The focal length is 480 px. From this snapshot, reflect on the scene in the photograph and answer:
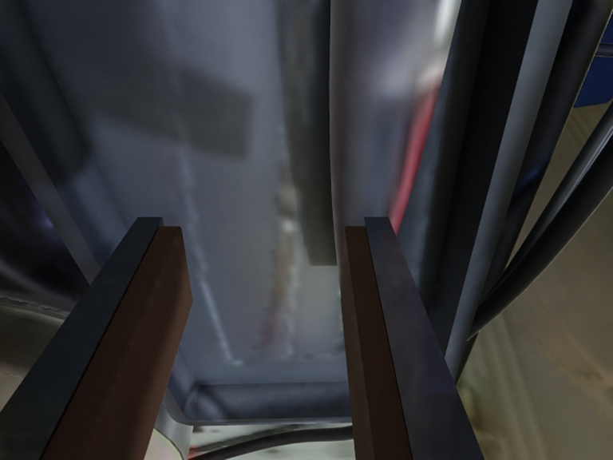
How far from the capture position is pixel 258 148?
10.4cm

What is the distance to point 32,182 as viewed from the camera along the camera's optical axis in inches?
3.76

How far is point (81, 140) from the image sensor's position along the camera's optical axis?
0.102m

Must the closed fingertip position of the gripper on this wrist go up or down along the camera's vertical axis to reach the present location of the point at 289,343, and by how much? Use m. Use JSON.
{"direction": "down", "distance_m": 0.032}

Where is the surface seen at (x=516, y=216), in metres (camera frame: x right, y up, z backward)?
(0.063, 0.004, -0.146)

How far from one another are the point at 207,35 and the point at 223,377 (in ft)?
0.412

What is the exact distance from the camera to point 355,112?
3.04 inches

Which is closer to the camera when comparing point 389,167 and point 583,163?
point 389,167

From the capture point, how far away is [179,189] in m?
0.112

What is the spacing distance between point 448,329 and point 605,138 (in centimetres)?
6.3

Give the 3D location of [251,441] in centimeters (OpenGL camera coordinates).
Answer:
(-3.0, -11.3, -25.7)

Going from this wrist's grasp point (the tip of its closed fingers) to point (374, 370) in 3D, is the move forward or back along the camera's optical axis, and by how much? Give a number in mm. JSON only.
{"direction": "back", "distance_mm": 29}

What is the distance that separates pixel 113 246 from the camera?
0.386 ft

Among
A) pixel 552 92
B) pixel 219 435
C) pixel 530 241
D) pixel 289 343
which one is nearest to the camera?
pixel 552 92

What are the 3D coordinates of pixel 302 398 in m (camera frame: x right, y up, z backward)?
(-0.001, -0.061, -0.175)

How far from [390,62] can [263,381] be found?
0.449 feet

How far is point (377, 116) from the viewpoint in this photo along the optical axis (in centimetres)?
7.5

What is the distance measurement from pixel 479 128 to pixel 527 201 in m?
0.057

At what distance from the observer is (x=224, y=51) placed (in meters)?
0.089

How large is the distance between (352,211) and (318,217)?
0.084 feet

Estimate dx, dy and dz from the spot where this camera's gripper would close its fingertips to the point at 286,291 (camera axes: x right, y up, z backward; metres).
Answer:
(0.001, -0.012, -0.063)

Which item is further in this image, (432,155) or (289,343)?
(289,343)

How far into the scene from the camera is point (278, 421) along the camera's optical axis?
0.568 feet

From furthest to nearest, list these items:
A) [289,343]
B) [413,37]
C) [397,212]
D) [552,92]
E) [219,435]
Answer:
[219,435] → [289,343] → [552,92] → [397,212] → [413,37]

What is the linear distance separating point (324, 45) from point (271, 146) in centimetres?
2.5

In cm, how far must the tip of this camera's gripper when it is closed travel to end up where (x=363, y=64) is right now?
3.4
